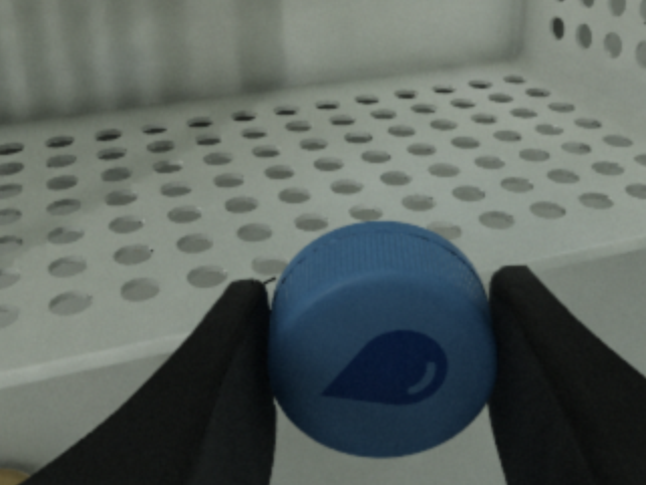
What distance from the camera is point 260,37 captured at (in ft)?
0.94

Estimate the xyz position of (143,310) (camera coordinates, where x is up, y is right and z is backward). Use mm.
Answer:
(-14, -39, -179)

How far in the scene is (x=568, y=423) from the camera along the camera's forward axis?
7.8 cm

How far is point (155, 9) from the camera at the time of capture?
0.27 m

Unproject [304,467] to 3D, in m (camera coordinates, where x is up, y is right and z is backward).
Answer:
(-0.103, -0.008, -0.387)

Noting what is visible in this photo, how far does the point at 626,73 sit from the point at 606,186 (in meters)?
0.07

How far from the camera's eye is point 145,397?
8.6 centimetres

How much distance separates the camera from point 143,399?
8.6cm

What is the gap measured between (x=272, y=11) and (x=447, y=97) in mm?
71

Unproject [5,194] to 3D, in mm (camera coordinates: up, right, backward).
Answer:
(18, -113, -287)

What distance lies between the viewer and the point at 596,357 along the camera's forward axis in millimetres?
87

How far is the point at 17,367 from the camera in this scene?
0.16 m

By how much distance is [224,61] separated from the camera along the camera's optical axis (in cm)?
28.8

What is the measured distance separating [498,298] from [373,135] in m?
0.16

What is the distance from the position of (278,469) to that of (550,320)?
30.5 cm

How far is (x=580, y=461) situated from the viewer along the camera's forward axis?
7.3cm
